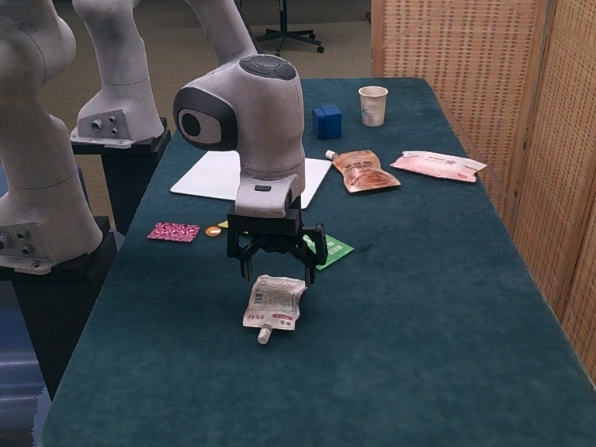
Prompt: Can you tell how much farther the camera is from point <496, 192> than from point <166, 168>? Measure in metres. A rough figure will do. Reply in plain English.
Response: From the viewpoint, point <496, 192> is farther than point <166, 168> by approximately 0.6 m.

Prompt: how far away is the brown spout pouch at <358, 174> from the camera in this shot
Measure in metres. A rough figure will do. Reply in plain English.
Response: The depth of the brown spout pouch at <358, 174> is 1.3 m.

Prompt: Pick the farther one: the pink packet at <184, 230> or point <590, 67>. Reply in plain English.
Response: Out of the pink packet at <184, 230> and point <590, 67>, the one further from the camera is point <590, 67>.

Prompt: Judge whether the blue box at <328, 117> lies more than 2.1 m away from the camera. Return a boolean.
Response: False

